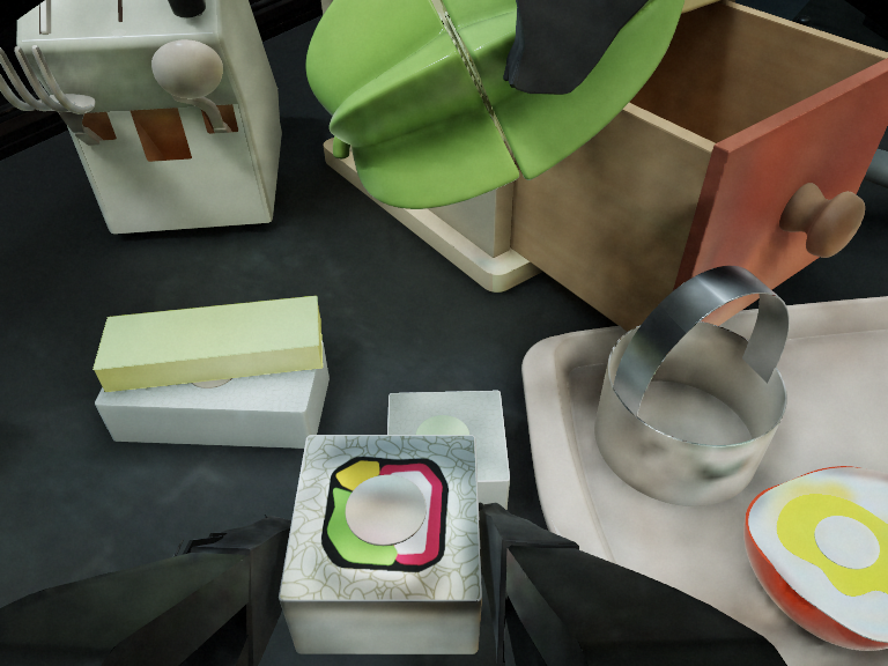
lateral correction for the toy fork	Left 130 mm
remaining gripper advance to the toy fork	156 mm
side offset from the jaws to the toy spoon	Left 81 mm
